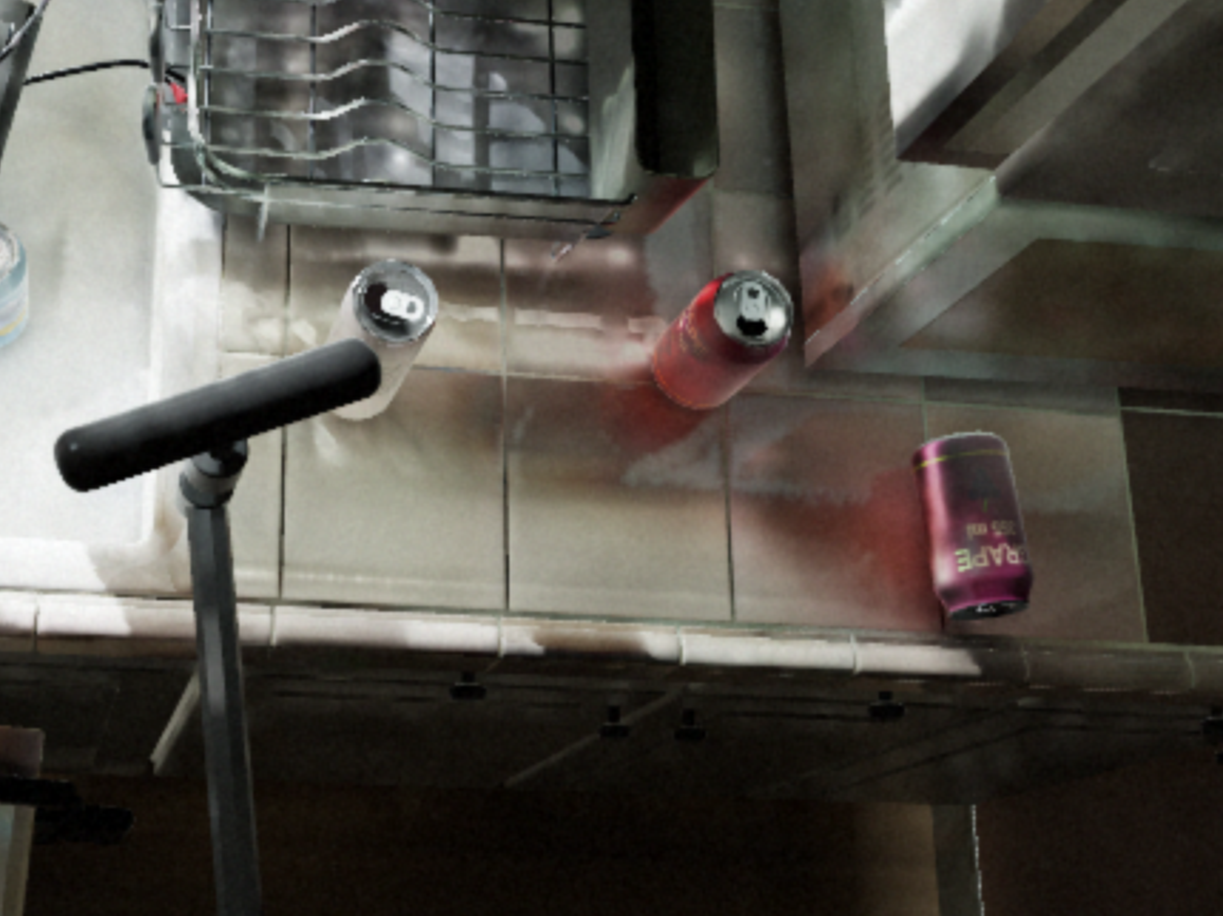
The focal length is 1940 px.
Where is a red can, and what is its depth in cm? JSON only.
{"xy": [703, 337], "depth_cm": 128.4}
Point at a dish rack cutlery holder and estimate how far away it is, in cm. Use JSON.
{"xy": [675, 95], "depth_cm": 135.1}
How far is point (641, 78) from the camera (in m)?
1.390
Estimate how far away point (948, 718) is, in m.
1.616
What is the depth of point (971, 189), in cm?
115.1
